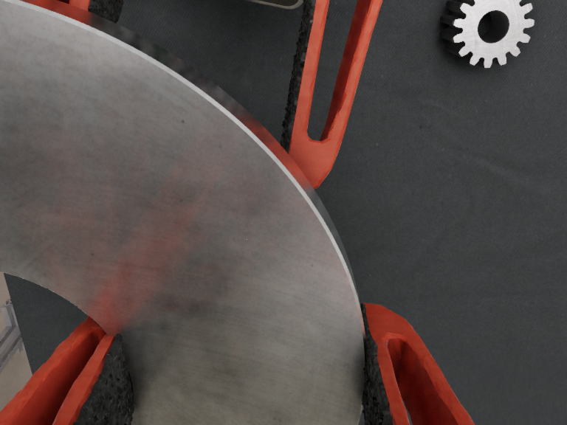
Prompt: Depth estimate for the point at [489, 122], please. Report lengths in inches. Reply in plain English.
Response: 12.7 inches, roughly.

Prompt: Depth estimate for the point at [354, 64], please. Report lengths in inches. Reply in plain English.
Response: 3.7 inches, roughly.

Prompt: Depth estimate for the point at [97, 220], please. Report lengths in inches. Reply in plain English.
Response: 3.3 inches, roughly.

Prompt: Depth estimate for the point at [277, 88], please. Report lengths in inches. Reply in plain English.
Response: 12.3 inches, roughly.

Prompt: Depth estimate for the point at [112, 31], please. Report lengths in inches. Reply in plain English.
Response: 2.9 inches, roughly.

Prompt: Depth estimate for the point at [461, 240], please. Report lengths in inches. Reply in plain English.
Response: 13.9 inches, roughly.

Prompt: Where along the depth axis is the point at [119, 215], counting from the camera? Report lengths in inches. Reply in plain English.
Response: Maybe 3.3 inches.

